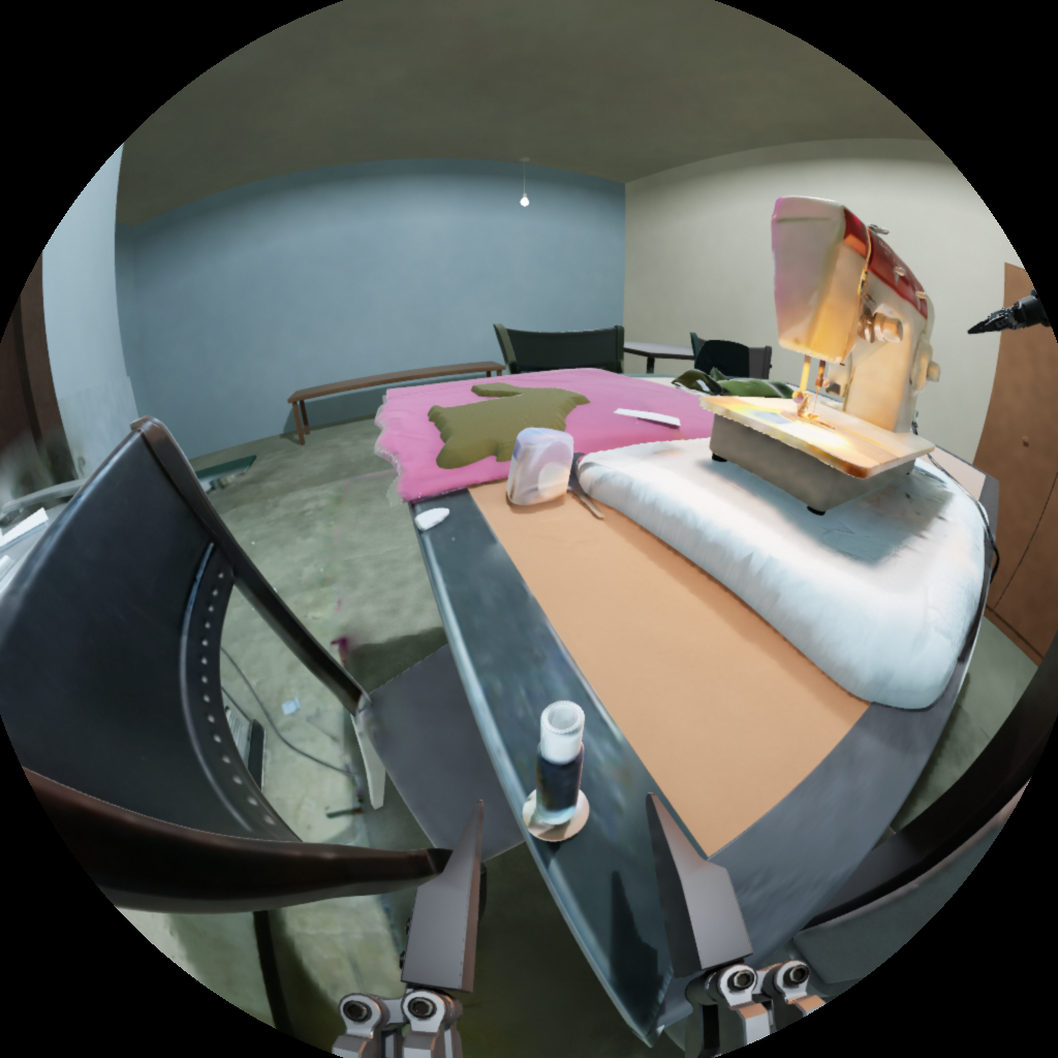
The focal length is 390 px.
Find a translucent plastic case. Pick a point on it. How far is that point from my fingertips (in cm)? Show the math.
Where the fingertips would meet: pixel (566, 798), depth ≈ 9.5 cm
Translucent plastic case: pixel (545, 478), depth ≈ 32.4 cm
Ahead = object depth − fingertip depth = 32.4 − 9.5 = 22.9 cm
Right of the fingertips ≈ 0.2 cm
Down from the fingertips ≈ -12.2 cm
Straight-line distance = √(ahead² + right² + down²) = √(22.9² + 0.2² + (-12.2)²) = 25.9 cm
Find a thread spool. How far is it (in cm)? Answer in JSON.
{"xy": [542, 811], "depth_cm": 10.8}
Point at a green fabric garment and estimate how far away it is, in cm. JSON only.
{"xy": [518, 411], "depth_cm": 53.6}
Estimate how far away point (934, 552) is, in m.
0.18
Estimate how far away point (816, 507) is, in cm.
24.6
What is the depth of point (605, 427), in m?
0.52
